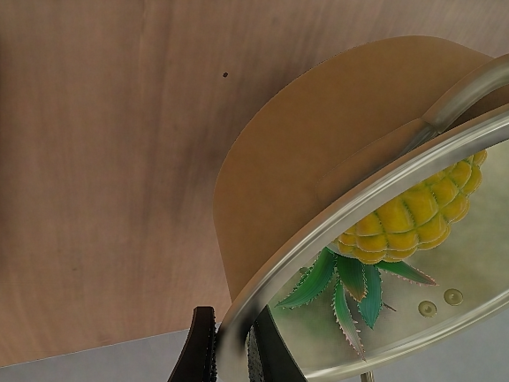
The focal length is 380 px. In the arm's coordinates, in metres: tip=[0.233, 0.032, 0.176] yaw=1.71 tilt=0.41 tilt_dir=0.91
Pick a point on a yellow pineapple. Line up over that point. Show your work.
Yellow pineapple: pixel (421, 221)
Spot straight below the gripper: (167, 143)
Offset right in the image ≈ 0.060 m
Offset up in the image ≈ 0.038 m, ignoring height (the point only appears below the landing spot because of the viewpoint)
Image right, in the arm's axes = (cos(yaw), sin(yaw)) = (cos(1.71), sin(1.71)) = (-0.139, 0.990)
Image up, in the arm's axes = (-sin(yaw), cos(yaw)) = (-0.990, -0.139)
Move = offset right * image right + offset up * image up = 0.060 * (-0.139, 0.990) + 0.038 * (-0.990, -0.139) = (-0.046, 0.054) m
Target = tip + move = (0.233, 0.032) + (-0.046, 0.054) = (0.187, 0.086) m
Distance to move = sqrt((-0.046)^2 + 0.054^2) = 0.071 m
Lined up to begin with (within 0.02 m)? 0.071 >= 0.02, so no
